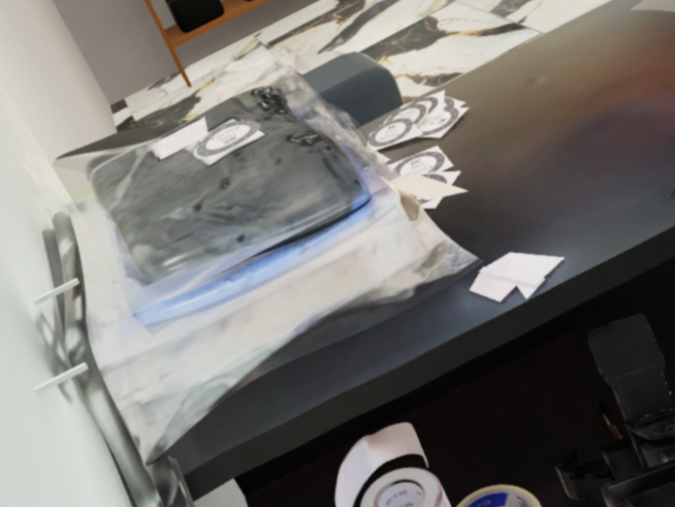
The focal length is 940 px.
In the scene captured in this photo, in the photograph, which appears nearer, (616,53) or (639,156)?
(639,156)

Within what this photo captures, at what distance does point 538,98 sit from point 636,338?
285 mm

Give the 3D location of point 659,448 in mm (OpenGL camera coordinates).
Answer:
(226, -137, -672)

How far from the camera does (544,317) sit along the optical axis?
68.7cm

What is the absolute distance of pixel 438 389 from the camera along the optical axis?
3.728 feet

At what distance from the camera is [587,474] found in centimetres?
81.9

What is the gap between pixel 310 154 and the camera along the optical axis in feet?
2.319

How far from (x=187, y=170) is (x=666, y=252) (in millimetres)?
368

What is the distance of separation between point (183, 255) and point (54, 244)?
5.18 inches

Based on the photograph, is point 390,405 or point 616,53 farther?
point 390,405

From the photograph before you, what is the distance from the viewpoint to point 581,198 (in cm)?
75.6

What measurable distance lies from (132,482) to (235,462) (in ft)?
0.340

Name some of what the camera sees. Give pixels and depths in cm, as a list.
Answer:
- bagged garment (286, 184): 69.1 cm

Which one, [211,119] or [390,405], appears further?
[390,405]

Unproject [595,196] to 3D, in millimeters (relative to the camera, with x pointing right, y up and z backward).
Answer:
(201, 44, -752)

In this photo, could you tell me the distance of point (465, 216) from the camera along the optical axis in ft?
2.616

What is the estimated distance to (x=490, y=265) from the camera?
72.0cm

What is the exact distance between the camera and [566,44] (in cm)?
99.8
